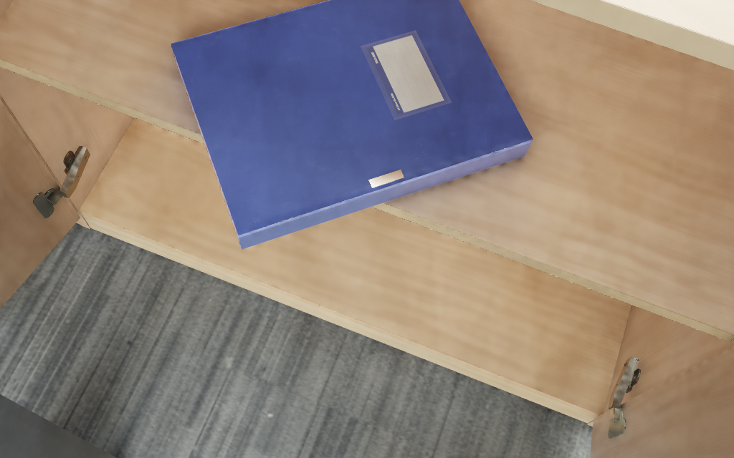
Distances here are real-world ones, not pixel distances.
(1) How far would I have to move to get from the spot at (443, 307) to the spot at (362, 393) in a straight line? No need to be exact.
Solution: 0.2 m.
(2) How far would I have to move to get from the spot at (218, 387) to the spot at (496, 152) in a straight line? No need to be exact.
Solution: 0.6 m.
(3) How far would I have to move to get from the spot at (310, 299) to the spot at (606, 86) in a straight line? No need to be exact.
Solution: 0.5 m.
